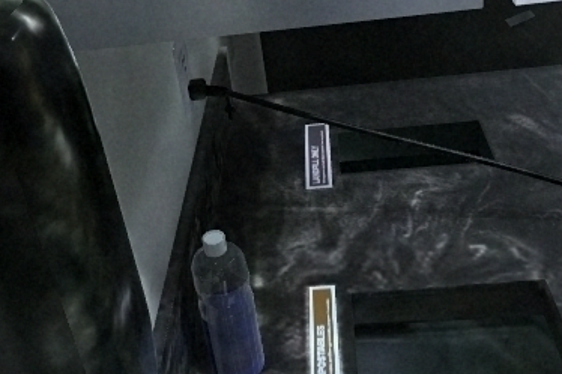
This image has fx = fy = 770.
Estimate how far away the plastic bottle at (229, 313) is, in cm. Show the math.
True size ≈ 5.7 cm
Endpoints: (201, 319), (255, 309)
Apparent size = sqrt((255 - 201)^2 + (319 - 309)^2) = 55 px
Depth = focal length * true size / apparent size = 770 * 5.7 / 55 = 79.8 cm
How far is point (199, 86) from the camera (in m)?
1.064
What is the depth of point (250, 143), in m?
1.298
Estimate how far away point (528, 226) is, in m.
1.010
